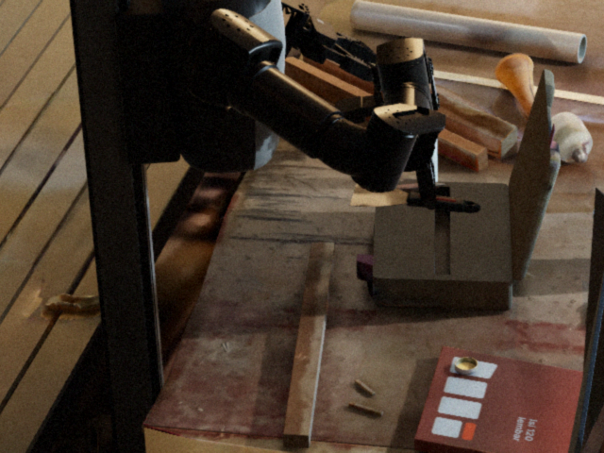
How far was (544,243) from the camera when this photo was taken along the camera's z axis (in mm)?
4452

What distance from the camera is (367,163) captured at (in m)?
3.772

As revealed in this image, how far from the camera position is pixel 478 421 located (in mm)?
3962

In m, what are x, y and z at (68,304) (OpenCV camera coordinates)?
(-0.445, 0.148, 4.734)

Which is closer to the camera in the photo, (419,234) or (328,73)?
(419,234)

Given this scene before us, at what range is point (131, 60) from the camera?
4.047 metres

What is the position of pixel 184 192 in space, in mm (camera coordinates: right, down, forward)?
(-245, -70, 5189)

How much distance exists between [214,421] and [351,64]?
0.807m

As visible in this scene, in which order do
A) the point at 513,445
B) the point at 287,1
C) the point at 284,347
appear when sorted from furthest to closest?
the point at 287,1 > the point at 284,347 > the point at 513,445

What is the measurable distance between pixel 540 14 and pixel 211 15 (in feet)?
4.944

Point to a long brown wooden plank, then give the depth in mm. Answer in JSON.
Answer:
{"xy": [305, 376], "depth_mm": 4081}

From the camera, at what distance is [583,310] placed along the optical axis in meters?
4.263

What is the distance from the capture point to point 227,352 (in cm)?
419.5

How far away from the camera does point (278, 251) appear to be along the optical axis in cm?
446.3

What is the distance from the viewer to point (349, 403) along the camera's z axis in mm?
4043

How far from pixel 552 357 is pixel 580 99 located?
0.895m

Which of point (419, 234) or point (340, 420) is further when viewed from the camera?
point (419, 234)

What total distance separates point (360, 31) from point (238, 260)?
3.000ft

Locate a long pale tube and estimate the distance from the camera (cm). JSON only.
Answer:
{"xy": [477, 37], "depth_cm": 507.0}

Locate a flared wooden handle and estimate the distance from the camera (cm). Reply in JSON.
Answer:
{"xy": [518, 80], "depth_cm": 486.9}

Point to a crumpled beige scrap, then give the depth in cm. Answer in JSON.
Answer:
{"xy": [68, 304], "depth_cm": 473.4}
